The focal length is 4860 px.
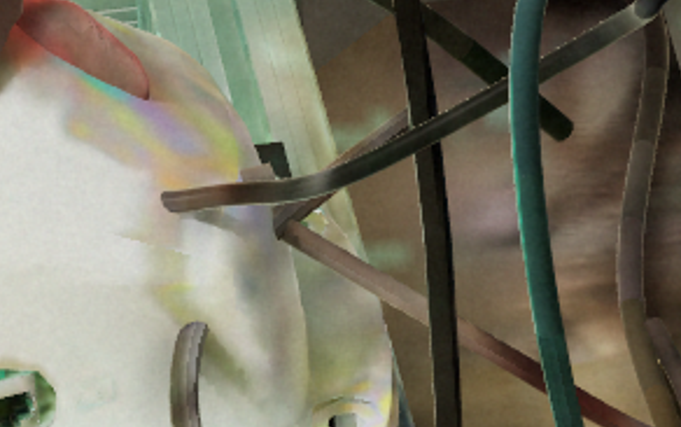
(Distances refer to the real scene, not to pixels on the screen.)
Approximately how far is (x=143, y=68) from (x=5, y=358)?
7.6 centimetres

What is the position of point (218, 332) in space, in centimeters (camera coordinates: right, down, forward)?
(-2.7, 2.6, 107.1)

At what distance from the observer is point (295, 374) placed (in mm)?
1098

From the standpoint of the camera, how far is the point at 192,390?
1.05m

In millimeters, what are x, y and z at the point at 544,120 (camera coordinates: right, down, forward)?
(51, -23, 1207)

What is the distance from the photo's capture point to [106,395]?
1.07m

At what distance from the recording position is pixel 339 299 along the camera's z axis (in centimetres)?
114.1

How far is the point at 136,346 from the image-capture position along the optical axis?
106.6 cm

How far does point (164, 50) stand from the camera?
3.671ft

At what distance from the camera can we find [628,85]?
4.311 feet

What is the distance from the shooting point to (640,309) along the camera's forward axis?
47.88 inches

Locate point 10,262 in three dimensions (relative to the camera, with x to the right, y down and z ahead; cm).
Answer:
(-7.1, 1.1, 104.5)

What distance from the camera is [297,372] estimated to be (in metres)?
1.10

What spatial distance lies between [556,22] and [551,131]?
0.14 m
